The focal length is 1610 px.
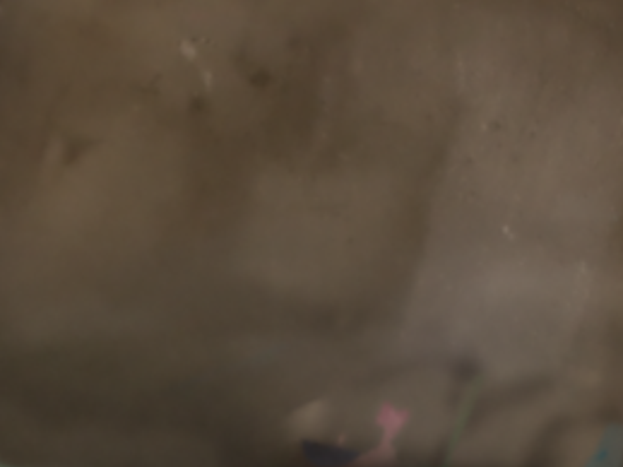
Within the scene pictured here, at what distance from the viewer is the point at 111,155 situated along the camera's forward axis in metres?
1.531

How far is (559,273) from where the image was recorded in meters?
1.581

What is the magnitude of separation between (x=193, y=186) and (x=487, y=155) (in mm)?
280

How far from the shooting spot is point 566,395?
1687 mm

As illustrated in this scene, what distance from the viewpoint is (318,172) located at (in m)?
1.525

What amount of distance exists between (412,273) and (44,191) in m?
0.361

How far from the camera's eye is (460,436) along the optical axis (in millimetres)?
1736

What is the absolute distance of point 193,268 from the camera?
1.611 metres

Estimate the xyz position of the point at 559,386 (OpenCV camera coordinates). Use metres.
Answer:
(0.261, 0.161, 1.678)

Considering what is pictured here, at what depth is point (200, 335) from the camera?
1668 millimetres

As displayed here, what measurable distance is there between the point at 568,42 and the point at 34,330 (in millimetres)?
632

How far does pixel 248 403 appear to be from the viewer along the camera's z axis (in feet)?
5.658

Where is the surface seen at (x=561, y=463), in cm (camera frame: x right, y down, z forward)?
(27.5, 25.4, 175.2)

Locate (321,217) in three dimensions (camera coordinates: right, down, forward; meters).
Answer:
(0.010, -0.015, 1.559)

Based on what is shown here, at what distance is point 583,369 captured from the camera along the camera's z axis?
5.449ft
